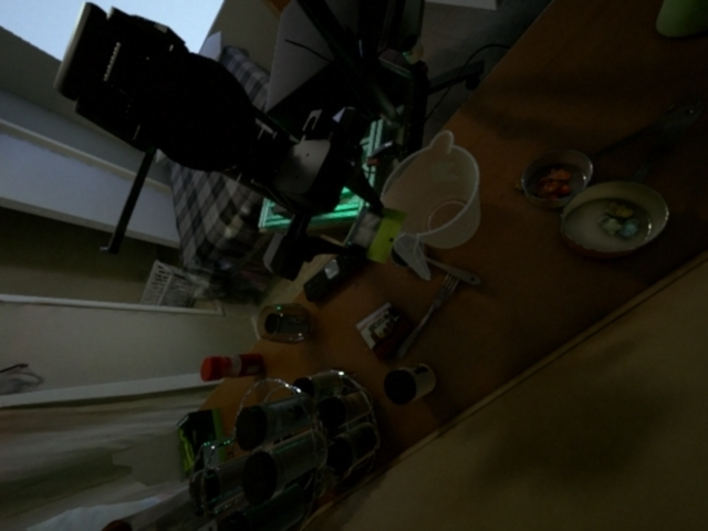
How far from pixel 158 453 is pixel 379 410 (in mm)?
595

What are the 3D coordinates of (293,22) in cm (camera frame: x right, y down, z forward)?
(-19.1, -77.0, 77.6)

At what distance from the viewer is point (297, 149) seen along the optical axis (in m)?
0.21

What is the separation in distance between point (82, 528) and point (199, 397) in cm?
101.3

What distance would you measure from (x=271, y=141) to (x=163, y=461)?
0.81 m

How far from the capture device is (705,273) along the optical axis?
0.20 metres

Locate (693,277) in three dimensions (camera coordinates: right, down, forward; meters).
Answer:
(0.296, 0.010, 0.214)

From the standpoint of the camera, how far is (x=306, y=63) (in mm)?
672

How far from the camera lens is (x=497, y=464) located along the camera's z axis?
0.15m

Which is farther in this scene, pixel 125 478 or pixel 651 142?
pixel 125 478

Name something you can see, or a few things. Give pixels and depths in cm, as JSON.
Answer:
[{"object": "plastic measuring jug", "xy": [435, 215], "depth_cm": 44.2}, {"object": "spice jar", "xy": [285, 409], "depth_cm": 29.7}, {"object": "red lid seasoning bottle", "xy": [243, 362], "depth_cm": 58.8}, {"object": "small round container", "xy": [582, 174], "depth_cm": 32.9}, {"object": "green packet", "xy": [374, 219], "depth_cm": 30.9}]

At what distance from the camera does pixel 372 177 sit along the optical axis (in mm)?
640

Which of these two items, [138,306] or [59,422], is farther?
[138,306]

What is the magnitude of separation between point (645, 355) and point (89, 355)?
1.84 m

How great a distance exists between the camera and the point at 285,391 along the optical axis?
22.26 inches

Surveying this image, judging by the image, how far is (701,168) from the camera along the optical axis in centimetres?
27.0

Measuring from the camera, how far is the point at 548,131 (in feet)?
1.20

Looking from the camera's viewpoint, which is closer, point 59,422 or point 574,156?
point 574,156
